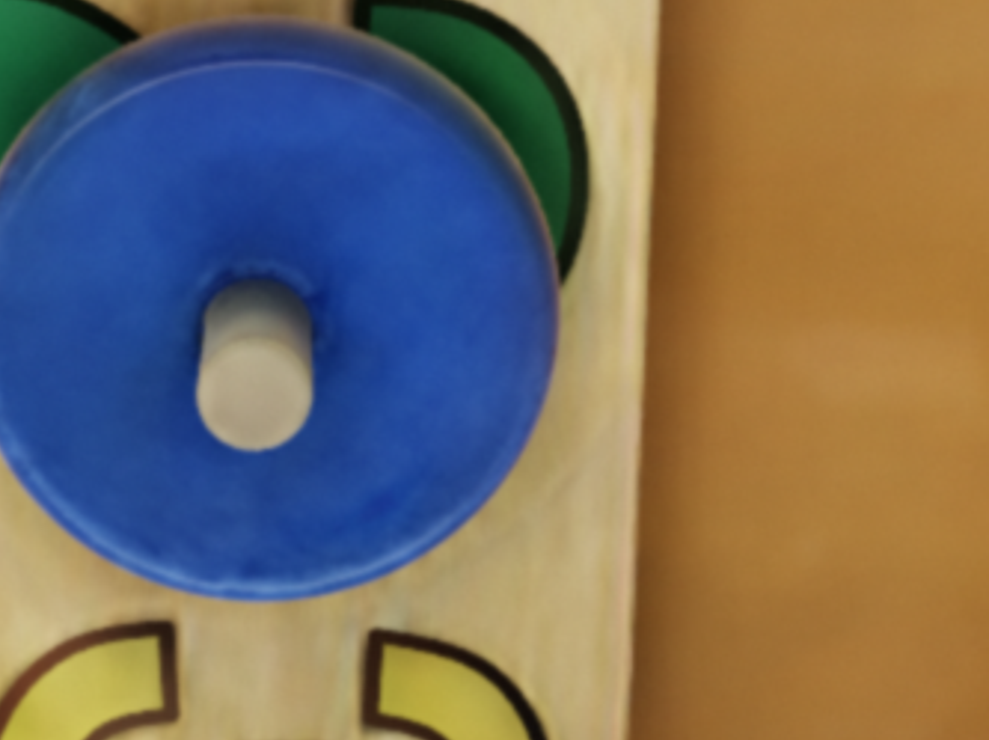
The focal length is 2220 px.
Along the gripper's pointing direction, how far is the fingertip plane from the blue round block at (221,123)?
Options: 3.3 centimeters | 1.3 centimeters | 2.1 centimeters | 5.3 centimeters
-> 3.3 centimeters
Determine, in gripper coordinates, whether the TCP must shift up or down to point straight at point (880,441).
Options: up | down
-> down
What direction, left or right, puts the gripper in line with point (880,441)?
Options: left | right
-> right
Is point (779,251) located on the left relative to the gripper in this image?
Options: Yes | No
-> No
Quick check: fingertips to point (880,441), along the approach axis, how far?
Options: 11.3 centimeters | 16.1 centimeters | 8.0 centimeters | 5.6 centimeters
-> 5.6 centimeters
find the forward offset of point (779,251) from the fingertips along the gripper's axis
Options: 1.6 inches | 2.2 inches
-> 2.2 inches
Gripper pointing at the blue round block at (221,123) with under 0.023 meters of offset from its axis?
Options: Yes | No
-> Yes
